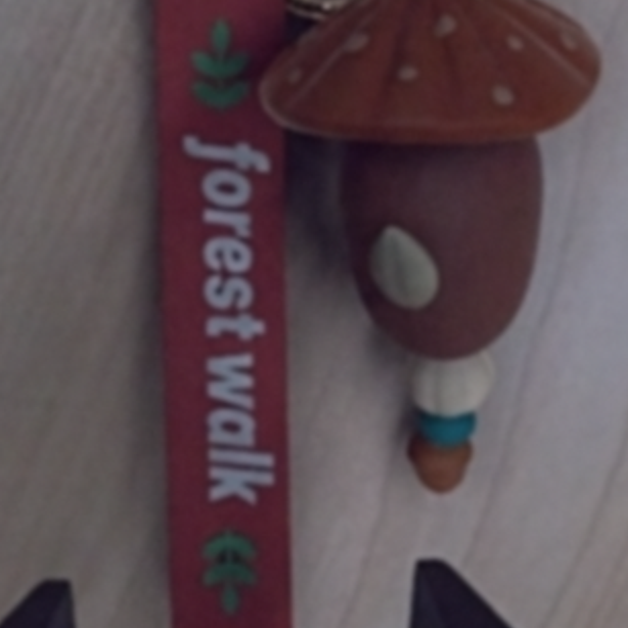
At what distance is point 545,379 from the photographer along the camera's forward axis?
148 millimetres

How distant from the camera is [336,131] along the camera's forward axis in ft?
0.329

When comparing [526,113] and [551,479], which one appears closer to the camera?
[526,113]

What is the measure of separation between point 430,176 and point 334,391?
4.6 cm

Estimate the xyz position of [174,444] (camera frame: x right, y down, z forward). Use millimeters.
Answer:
(-18, 17, 136)

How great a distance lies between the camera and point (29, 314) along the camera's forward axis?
140 mm

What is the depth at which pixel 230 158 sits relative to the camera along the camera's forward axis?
129 millimetres

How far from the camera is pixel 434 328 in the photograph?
119 millimetres

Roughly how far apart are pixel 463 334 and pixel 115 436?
0.177ft

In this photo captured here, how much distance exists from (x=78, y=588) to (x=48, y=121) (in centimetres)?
6.7

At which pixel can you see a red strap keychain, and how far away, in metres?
[399,52], 0.101 metres

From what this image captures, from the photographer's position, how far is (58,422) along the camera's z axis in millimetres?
145

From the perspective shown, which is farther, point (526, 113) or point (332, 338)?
point (332, 338)

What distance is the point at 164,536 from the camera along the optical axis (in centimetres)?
15.1

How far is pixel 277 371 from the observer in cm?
13.5

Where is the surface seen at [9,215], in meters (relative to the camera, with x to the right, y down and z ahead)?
(-0.040, -0.013, 0.136)

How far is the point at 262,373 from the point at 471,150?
0.043 m
